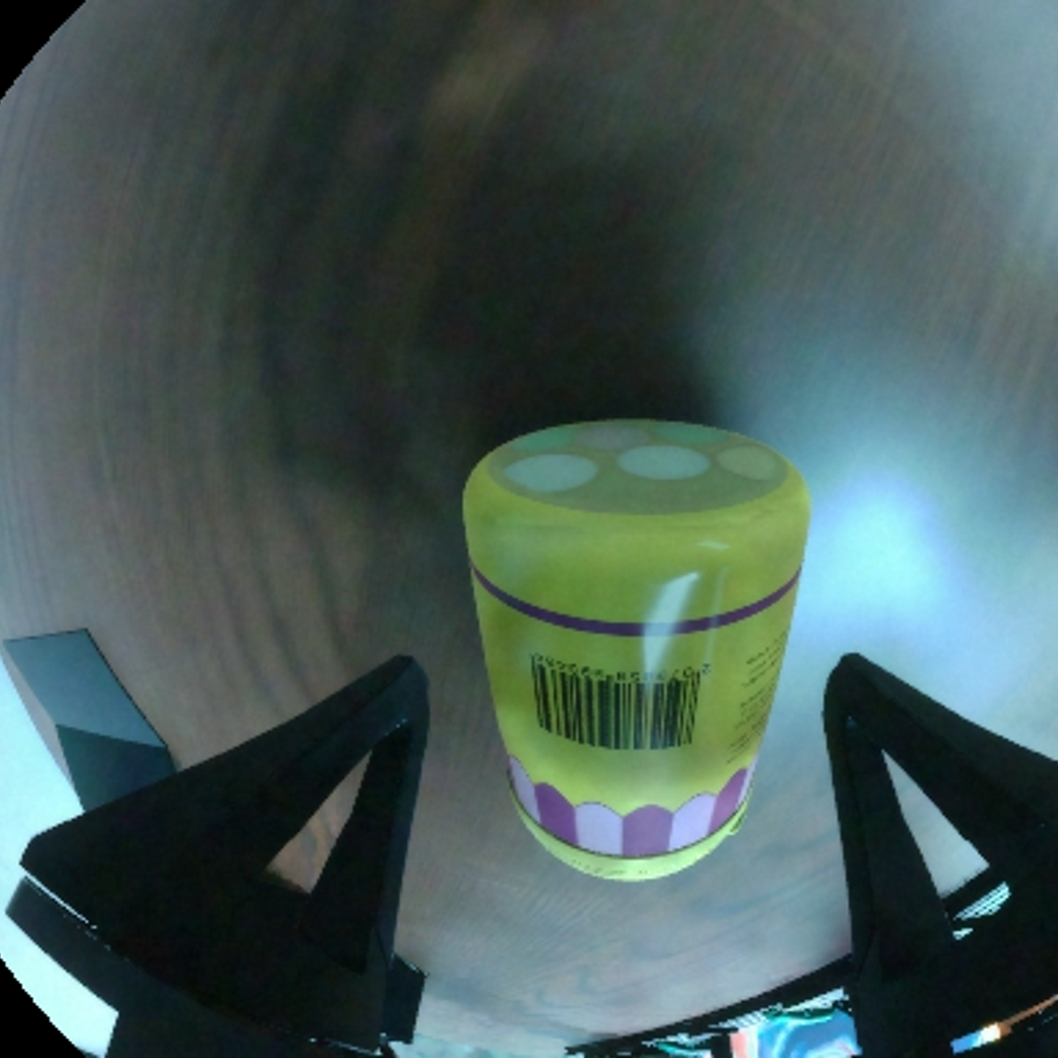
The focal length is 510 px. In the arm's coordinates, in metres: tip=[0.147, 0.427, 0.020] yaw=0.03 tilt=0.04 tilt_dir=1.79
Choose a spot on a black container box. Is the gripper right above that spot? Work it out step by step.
Black container box: pixel (122, 764)
Going straight down, the gripper lands at: (626, 587)
Gap right in the picture ~ -0.313 m
Gap up in the picture ~ -0.142 m
Picture right, in the arm's axes = (cos(yaw), sin(yaw)) = (cos(0.03), sin(0.03)) = (1.000, 0.030)
Picture up, in the arm's axes = (-sin(yaw), cos(yaw)) = (-0.030, 1.000)
Move = gap right * picture right + gap up * picture up = -0.313 * (1.000, 0.030) + (-0.142) * (-0.030, 1.000) = (-0.309, -0.151) m
Target = tip + move = (0.147, 0.427) + (-0.309, -0.151) = (-0.162, 0.276) m
Distance to move = sqrt((-0.309)**2 + (-0.151)**2) = 0.344 m
Lined up (within 0.02 m)? 0.344 >= 0.02, so no
